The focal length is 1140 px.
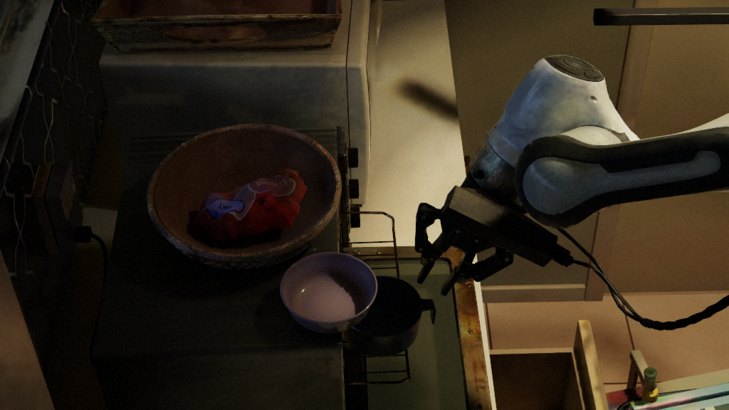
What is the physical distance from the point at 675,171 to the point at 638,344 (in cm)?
181.1

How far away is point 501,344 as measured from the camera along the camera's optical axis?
287.3cm

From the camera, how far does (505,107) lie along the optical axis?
4.344 ft

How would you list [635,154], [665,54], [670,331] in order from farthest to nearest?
[670,331] → [665,54] → [635,154]

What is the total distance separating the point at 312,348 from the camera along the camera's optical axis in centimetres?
134.7

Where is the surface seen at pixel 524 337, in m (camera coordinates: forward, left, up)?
(2.887, -0.406, -0.337)

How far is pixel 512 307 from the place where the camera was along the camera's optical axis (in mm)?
2962

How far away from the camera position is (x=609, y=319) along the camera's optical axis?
292.8 cm

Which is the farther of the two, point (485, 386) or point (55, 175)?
point (55, 175)

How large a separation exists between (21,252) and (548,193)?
75.9cm

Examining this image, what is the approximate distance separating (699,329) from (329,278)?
1.748 meters

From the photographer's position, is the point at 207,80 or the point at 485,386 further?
the point at 207,80

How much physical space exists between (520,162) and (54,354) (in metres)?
0.812

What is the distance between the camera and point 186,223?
1471 millimetres

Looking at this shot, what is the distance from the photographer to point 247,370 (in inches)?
53.95

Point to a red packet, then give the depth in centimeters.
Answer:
[259,200], 144.8 centimeters

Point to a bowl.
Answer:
(340, 282)

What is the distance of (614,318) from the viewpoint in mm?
2929

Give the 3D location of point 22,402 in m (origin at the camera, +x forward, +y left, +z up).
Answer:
(0.480, 0.144, -0.083)
